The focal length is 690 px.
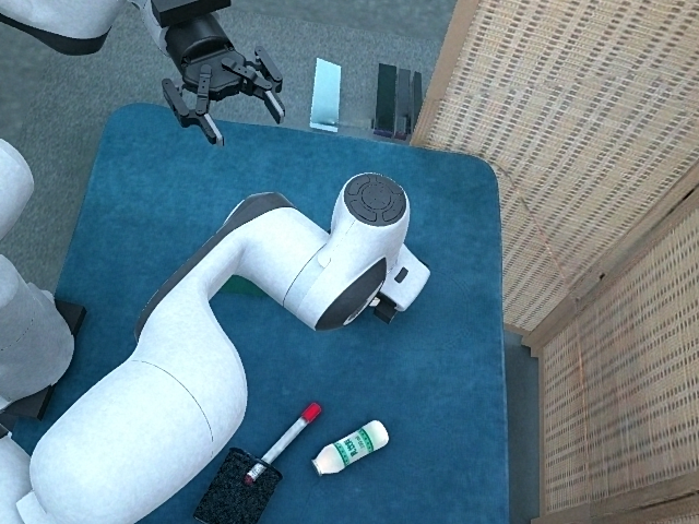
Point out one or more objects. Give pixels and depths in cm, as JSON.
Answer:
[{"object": "black mesh pen cup", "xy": [274, 477], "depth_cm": 90.2}]

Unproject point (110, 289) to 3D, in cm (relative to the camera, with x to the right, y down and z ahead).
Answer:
(-36.6, 4.3, 105.8)

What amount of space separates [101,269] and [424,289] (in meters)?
0.512

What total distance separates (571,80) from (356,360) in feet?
1.811

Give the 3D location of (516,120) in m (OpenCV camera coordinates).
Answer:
(0.287, -0.243, 1.187)

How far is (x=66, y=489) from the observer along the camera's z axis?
0.478m

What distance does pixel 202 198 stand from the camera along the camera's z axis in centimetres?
115.1

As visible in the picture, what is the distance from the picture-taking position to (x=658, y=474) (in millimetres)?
1173

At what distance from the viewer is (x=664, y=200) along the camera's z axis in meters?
1.247

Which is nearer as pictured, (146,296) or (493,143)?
(146,296)

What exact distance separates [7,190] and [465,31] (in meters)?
0.685

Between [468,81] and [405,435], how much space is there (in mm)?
578

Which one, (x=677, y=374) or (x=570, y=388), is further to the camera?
(x=570, y=388)

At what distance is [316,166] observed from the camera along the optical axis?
120.8 centimetres

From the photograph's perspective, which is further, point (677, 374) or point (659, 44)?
point (677, 374)

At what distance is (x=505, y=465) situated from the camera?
3.315 feet

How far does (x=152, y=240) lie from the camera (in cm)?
110.4

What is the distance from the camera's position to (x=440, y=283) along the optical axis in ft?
3.720
